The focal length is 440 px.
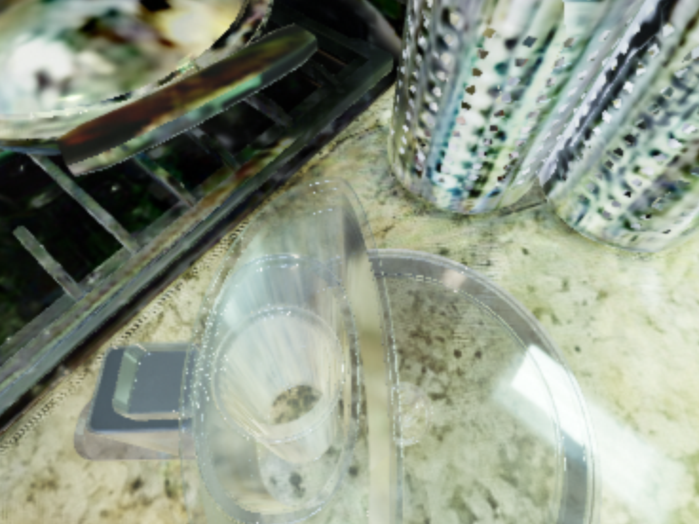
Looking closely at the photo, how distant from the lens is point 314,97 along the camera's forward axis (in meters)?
0.358

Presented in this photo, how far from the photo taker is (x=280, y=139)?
33.4 cm

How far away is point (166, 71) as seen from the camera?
0.252 meters

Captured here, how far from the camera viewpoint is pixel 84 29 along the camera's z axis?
0.238 meters

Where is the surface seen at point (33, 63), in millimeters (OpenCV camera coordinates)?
(-181, -115, 232)

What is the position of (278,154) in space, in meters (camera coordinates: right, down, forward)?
(-0.056, -0.087, 0.329)

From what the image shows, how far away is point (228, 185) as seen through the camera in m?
0.314

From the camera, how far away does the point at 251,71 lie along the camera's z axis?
21.3 cm

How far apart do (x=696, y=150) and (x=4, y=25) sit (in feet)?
1.277

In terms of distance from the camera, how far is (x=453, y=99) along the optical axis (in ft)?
0.793

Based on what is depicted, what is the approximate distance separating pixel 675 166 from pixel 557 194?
8.4cm

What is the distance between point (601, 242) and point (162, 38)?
323mm

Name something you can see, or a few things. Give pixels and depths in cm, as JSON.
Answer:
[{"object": "silver utensil holder", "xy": [606, 16], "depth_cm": 18.8}, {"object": "shiny domed pan lid", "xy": [65, 52], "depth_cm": 23.5}, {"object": "food processor attachment", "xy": [255, 367], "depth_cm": 17.9}]

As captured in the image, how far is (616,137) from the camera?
10.15 inches
